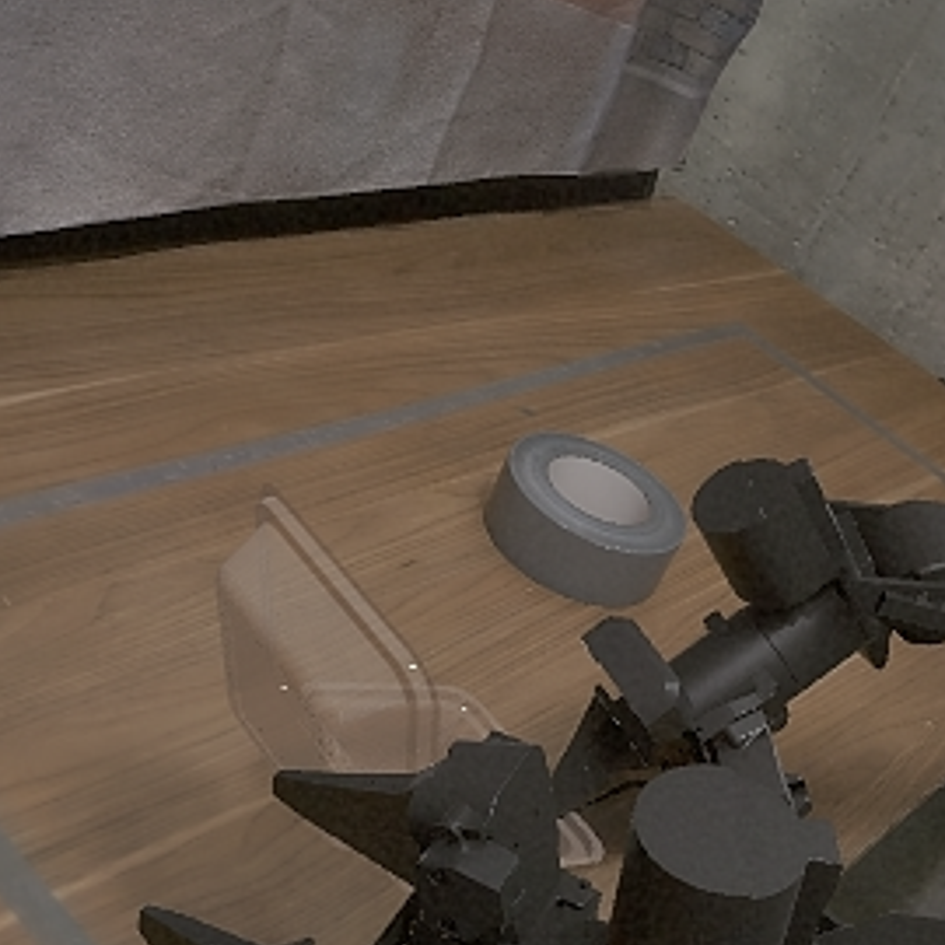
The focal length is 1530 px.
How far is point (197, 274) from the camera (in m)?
1.224
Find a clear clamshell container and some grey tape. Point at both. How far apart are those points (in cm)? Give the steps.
Clear clamshell container: at (278, 628), depth ≈ 62.3 cm
Grey tape: at (575, 512), depth ≈ 106.2 cm
Difference across the image ≈ 12.0 cm
Depth difference = 106.2 − 62.3 = 43.9 cm
Straight-line distance = √(difference across the image² + depth difference²) = √(12.0² + 43.9²) = 45.5 cm
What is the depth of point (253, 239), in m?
1.315
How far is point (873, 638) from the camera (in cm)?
84.6
